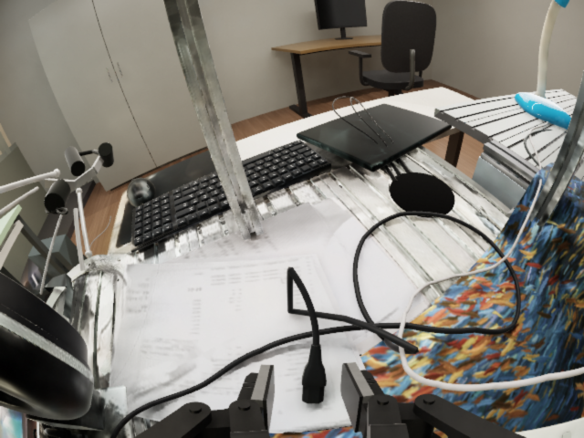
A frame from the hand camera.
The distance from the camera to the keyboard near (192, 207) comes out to 16.2 inches.
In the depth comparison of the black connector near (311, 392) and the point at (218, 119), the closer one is the black connector near (311, 392).
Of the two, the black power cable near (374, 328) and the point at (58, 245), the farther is the point at (58, 245).
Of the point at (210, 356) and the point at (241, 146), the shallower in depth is the point at (210, 356).
